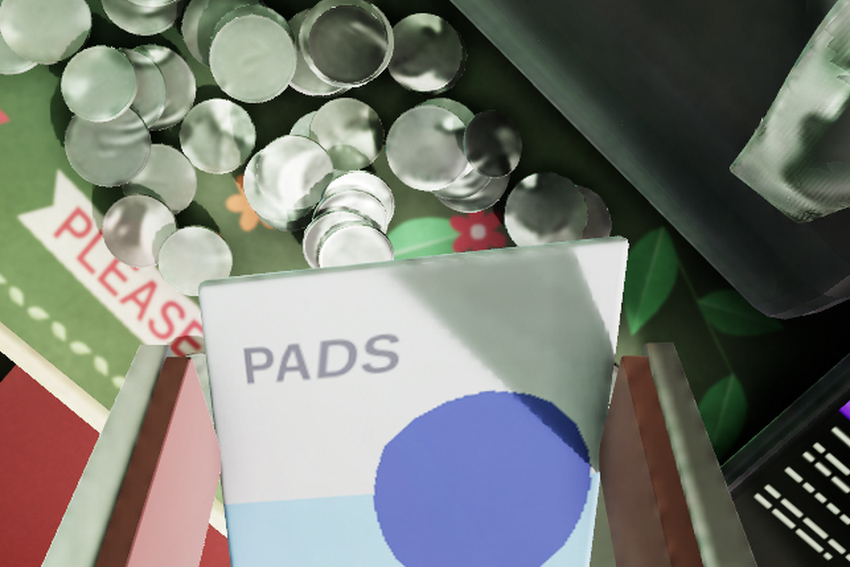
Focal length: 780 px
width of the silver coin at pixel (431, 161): 2.3 cm.
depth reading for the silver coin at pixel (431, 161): 22.5 cm.
